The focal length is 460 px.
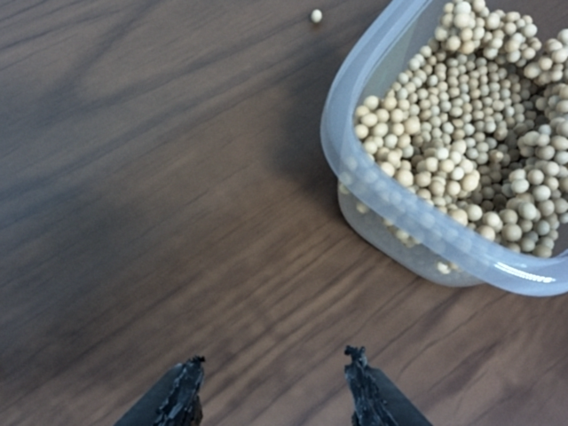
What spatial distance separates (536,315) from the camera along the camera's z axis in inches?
8.48

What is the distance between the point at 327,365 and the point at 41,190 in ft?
0.516

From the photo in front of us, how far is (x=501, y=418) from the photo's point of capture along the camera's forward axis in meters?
0.196

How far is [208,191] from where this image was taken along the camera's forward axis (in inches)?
8.96

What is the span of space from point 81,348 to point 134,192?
7.5 cm

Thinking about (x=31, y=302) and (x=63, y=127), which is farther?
(x=63, y=127)

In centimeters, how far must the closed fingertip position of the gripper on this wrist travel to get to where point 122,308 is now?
13.6

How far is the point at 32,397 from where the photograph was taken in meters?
0.186

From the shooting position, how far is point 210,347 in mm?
198

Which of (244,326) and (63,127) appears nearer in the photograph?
(244,326)

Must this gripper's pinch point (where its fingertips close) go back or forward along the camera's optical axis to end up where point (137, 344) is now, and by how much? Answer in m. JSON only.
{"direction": "forward", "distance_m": 0.111}

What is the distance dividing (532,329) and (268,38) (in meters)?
0.207

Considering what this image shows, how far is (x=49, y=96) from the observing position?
0.242 metres

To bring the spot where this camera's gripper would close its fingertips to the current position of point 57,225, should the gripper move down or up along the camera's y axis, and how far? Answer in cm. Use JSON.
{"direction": "up", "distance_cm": 2.7}

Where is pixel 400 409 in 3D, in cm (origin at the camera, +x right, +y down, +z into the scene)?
(1.7, 2.9, 6.7)

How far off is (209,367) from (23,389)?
0.245ft

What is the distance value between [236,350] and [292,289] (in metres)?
0.036

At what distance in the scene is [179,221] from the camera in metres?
0.220

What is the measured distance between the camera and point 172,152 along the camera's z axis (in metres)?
0.235

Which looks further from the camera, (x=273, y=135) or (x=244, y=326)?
(x=273, y=135)

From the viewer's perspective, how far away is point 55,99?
242mm

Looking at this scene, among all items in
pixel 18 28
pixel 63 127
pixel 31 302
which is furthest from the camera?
pixel 18 28

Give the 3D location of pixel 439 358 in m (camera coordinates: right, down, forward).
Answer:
(0.069, 0.065, 0.204)

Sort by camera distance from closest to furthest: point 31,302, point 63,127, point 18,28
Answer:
point 31,302
point 63,127
point 18,28

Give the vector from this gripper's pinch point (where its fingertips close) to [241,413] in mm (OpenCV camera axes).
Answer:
(-16, 49, 104)

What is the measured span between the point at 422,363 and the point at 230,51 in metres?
0.193

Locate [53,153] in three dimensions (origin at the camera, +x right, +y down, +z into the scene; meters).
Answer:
(-0.115, -0.029, 0.229)
